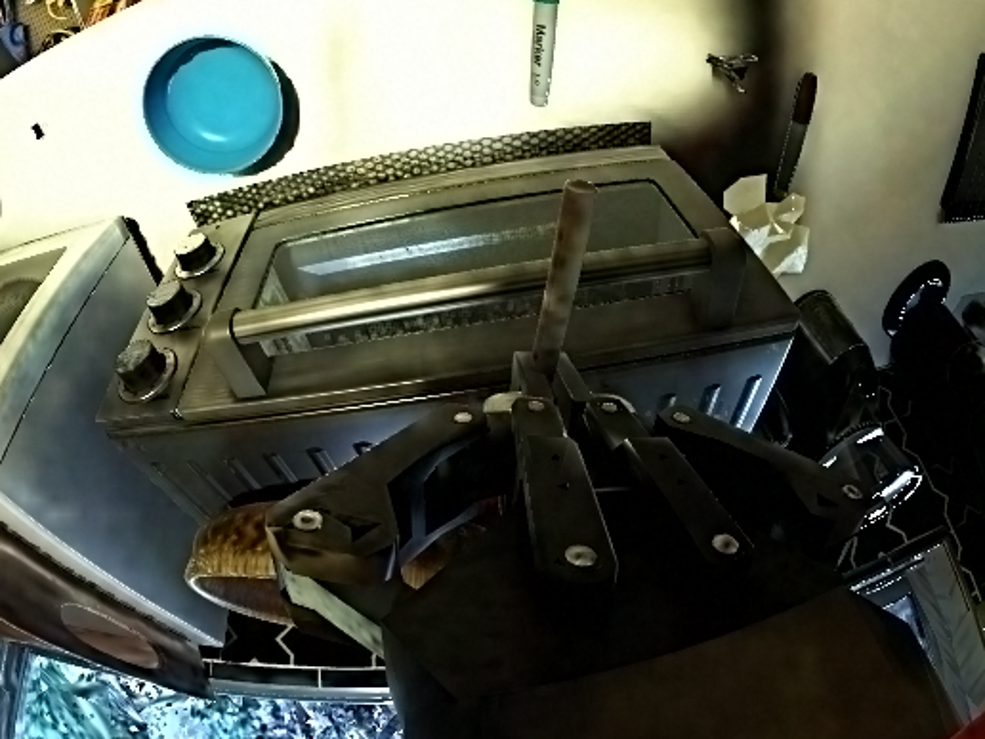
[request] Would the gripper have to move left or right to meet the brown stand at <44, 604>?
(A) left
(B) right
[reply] (A)
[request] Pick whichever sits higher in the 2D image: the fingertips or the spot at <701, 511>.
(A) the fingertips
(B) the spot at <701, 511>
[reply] (A)
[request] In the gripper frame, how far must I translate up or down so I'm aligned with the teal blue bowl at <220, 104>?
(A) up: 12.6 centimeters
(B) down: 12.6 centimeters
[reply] (A)
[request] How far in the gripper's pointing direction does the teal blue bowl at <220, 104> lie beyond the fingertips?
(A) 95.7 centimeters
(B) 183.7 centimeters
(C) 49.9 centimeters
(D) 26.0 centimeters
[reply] (D)
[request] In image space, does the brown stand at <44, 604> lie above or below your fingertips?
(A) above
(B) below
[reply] (B)
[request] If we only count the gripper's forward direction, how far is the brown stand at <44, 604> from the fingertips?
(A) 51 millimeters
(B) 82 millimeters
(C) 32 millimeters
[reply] (C)
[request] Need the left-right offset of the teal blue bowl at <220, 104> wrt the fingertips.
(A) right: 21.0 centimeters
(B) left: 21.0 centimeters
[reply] (B)
